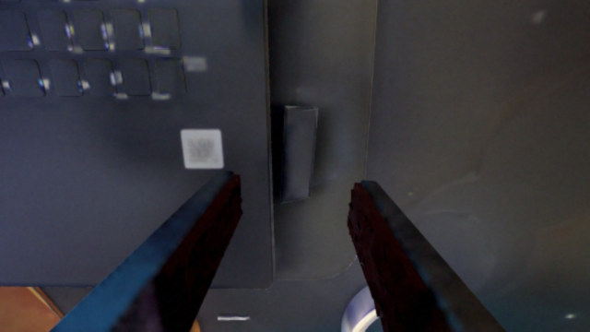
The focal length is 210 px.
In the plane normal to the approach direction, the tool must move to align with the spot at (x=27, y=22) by twelve centimetres left and six centimetres up.
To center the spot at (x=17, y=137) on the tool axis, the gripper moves thirteen centimetres left and one centimetre up.
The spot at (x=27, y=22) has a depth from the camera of nine centimetres.
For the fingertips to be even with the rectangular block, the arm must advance four centimetres.
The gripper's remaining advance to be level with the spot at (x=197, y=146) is three centimetres.
